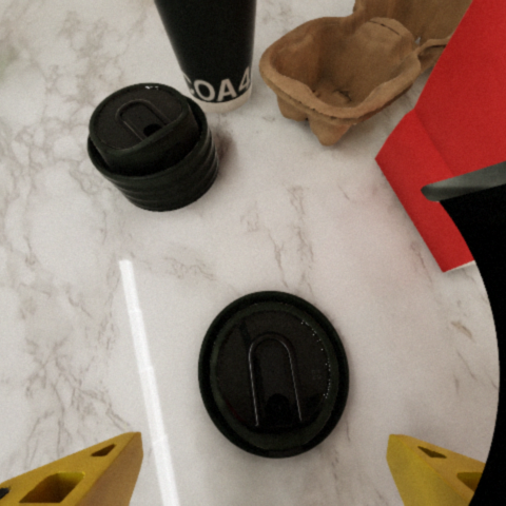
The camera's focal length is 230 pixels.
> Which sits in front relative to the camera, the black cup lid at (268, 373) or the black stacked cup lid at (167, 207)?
the black cup lid
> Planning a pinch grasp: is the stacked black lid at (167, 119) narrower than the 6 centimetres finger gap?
no
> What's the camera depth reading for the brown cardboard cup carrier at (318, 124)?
18.5 centimetres
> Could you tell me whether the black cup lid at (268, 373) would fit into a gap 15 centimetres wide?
yes
